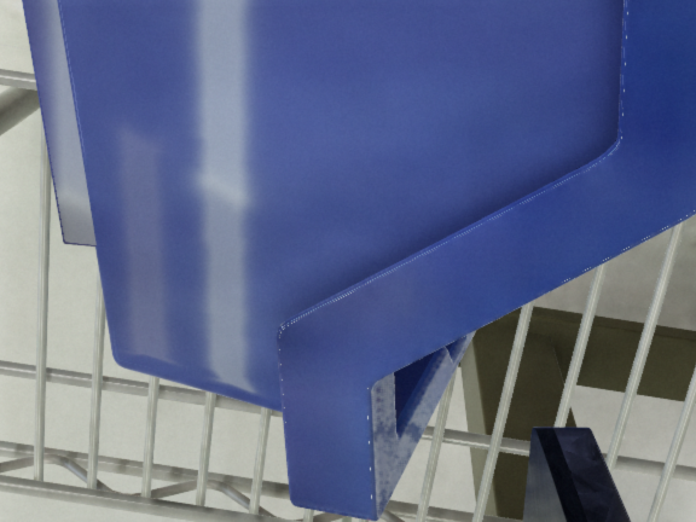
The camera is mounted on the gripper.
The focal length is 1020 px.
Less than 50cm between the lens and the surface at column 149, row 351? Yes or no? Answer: Yes
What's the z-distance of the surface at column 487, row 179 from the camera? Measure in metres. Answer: ~0.177m
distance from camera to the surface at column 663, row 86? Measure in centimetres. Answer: ~15.0cm
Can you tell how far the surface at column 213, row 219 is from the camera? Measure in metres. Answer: ~0.204m
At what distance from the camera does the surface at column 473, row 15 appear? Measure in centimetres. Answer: ~16.7cm
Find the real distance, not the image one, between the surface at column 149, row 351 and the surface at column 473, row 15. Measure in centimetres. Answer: ~10.6cm
